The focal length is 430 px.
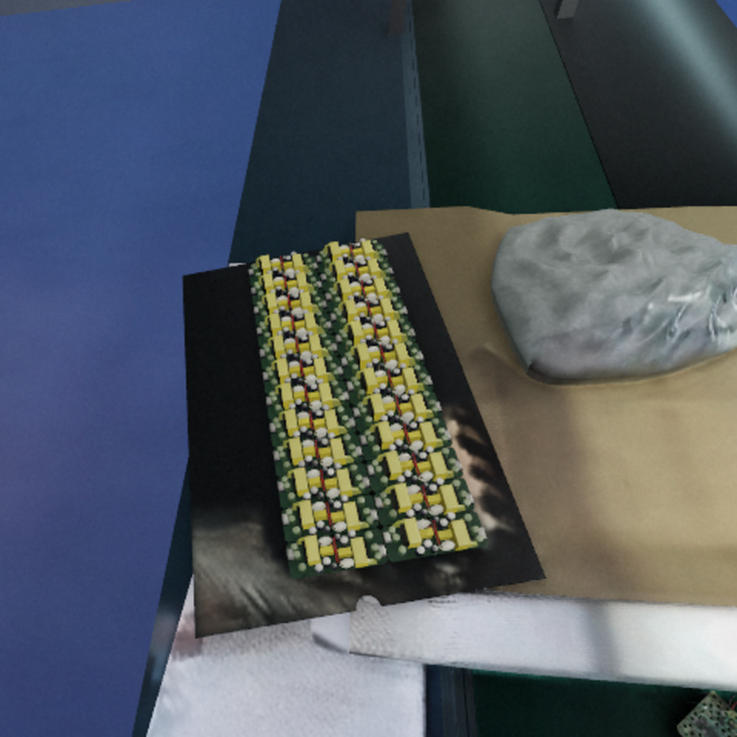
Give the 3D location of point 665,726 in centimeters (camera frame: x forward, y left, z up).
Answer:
(36.9, -25.1, -31.0)

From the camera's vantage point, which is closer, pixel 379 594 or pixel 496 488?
pixel 379 594

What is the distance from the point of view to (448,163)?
0.835m

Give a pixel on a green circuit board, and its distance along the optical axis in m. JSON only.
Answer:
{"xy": [713, 717], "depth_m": 0.360}

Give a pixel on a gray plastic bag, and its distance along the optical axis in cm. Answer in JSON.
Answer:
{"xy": [602, 288], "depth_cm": 55.1}

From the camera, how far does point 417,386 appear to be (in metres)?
0.511

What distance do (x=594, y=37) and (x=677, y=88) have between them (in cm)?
22.1

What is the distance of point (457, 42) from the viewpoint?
1.079 m

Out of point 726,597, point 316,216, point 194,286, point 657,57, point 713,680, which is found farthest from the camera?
point 657,57

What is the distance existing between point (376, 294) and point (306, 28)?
0.881 metres

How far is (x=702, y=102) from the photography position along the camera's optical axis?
0.921 m

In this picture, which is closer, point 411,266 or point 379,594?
point 379,594

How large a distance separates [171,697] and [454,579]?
294 millimetres

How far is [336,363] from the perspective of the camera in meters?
0.542

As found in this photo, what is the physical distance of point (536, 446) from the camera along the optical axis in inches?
19.86

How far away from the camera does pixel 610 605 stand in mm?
405

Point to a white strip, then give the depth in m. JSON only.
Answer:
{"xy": [405, 633], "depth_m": 0.377}

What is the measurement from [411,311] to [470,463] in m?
0.219

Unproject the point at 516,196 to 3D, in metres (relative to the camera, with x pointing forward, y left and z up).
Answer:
(0.784, -0.219, 0.256)

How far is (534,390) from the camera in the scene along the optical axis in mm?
552
